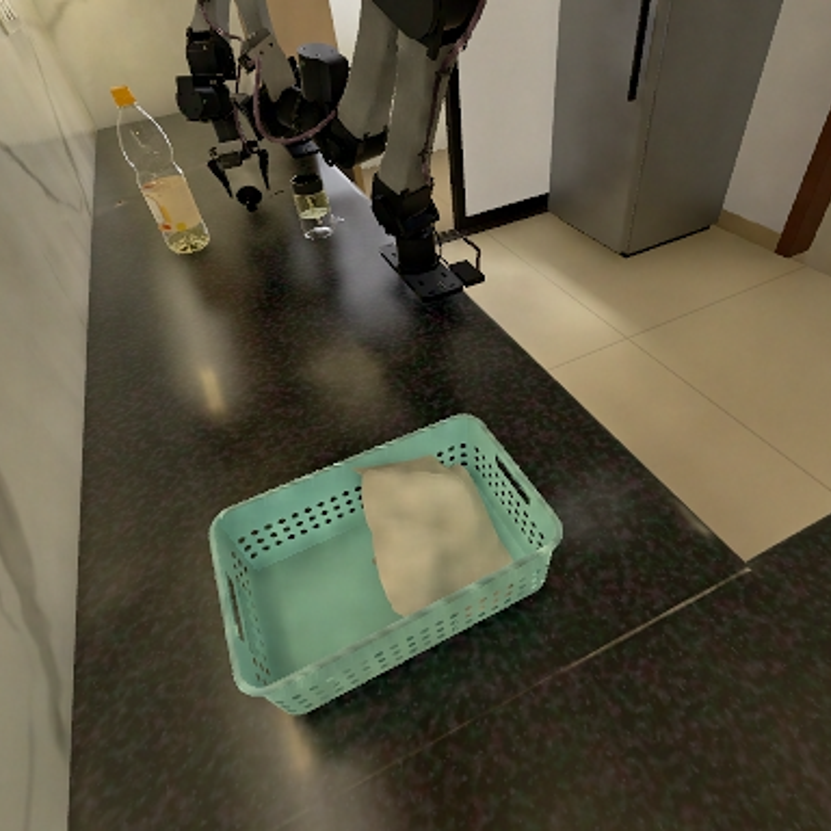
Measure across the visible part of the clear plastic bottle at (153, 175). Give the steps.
Real size ≈ 7.5 cm
Edges: (138, 183), (177, 165)
Apparent size = √((177 - 138)² + (183 - 165)²) = 43 px
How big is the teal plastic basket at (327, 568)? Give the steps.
Real size ≈ 26.8 cm
Edges: (225, 631), (527, 480)
Apparent size = √((527 - 225)² + (631 - 480)²) = 338 px
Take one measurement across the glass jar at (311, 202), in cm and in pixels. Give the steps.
Real size ≈ 12.1 cm
Edges: (304, 173), (320, 237)
Apparent size = √((320 - 304)² + (237 - 173)²) = 66 px
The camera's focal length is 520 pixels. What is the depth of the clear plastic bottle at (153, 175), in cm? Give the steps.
Distance = focal length · real size / apparent size = 520 · 7.5 / 43 = 90.7 cm
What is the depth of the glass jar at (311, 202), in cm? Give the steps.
Distance = focal length · real size / apparent size = 520 · 12.1 / 66 = 95.3 cm
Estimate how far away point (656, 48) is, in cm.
187.2
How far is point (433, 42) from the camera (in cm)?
56.1
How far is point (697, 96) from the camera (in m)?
2.08
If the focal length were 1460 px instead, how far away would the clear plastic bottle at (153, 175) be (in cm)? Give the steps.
Distance = focal length · real size / apparent size = 1460 · 7.5 / 43 = 254.7 cm
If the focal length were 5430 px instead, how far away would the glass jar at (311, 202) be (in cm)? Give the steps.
Distance = focal length · real size / apparent size = 5430 · 12.1 / 66 = 995.5 cm
